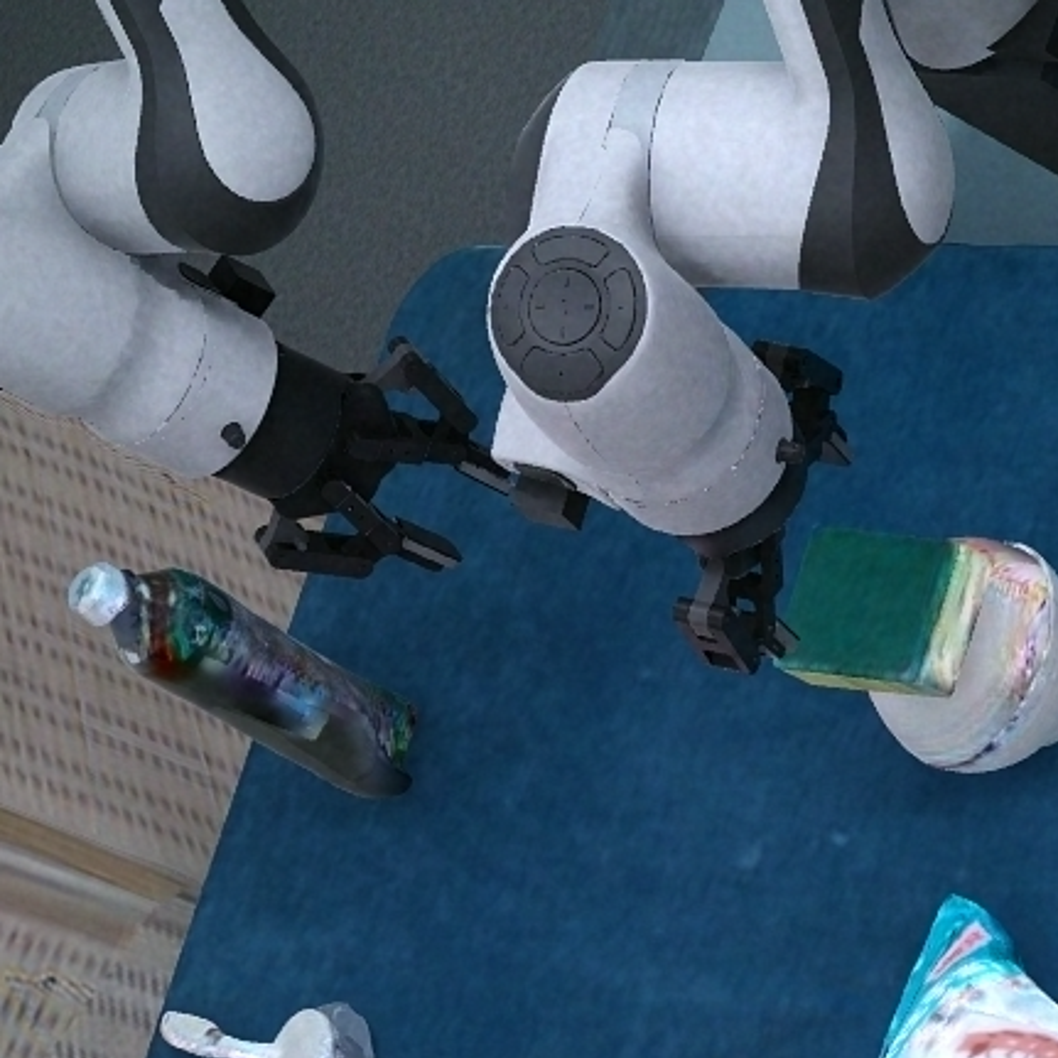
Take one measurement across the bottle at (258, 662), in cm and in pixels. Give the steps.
True span ≈ 6.1 cm
Edges: (223, 722), (279, 628)
Span in the image = sqrt((279 - 223)^2 + (722 - 628)^2) = 109 px
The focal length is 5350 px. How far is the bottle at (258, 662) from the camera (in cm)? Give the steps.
Depth = focal length * true span / span in the image = 5350 * 6.1 / 109 = 299.4 cm
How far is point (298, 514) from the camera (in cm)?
272.0
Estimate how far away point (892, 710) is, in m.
2.603
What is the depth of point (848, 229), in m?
2.210
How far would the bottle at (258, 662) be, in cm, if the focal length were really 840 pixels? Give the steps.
Depth = focal length * true span / span in the image = 840 * 6.1 / 109 = 47.0 cm
